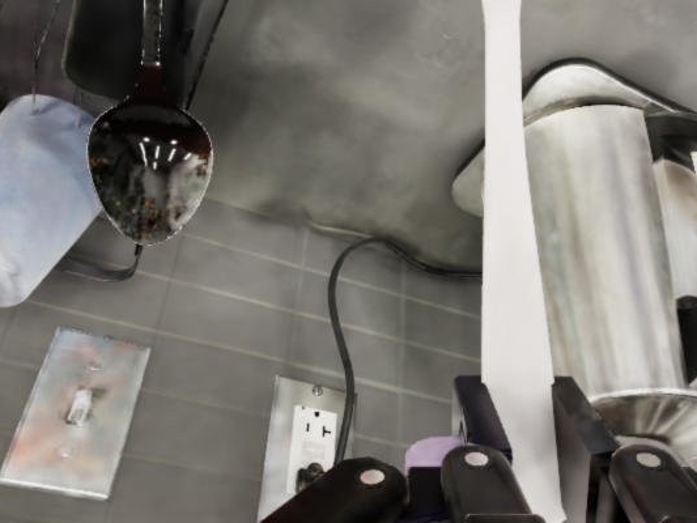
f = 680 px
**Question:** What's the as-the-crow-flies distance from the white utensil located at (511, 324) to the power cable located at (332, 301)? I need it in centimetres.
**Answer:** Roughly 35 cm in a straight line.

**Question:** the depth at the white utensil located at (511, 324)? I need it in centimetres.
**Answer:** Depth: 16 cm.

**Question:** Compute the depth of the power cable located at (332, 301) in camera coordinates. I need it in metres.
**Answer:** 0.50 m or so.

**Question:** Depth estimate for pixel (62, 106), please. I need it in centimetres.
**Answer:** 45 cm, roughly.

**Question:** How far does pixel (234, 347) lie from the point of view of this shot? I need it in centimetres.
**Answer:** 53 cm from the camera.

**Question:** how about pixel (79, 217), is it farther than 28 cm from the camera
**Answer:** Yes

